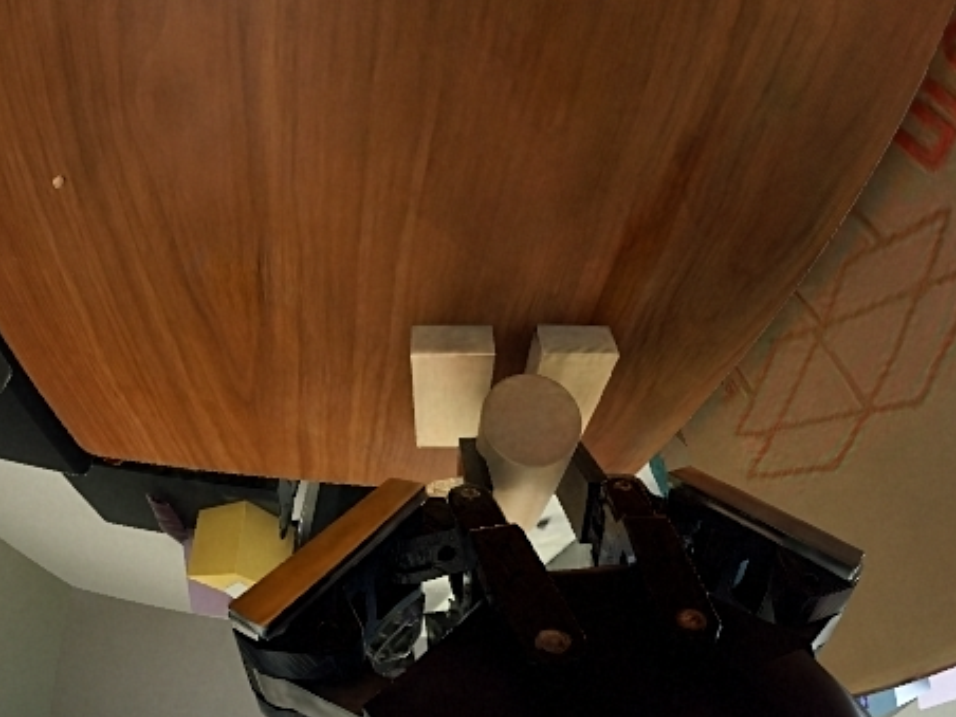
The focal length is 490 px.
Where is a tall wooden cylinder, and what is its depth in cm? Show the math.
Position in the image: (531, 432)
Opposite edges: (478, 425), (565, 469)
Apparent size = √((565 - 478)² + (469 - 425)²) = 97 px
Real size ≈ 3.0 cm
Depth = focal length · real size / apparent size = 490 · 3.0 / 97 = 15.2 cm
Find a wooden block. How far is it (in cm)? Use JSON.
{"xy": [436, 375], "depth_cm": 17.0}
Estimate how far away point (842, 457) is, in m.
0.150
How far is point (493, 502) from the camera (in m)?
0.117
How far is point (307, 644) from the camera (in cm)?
7.2
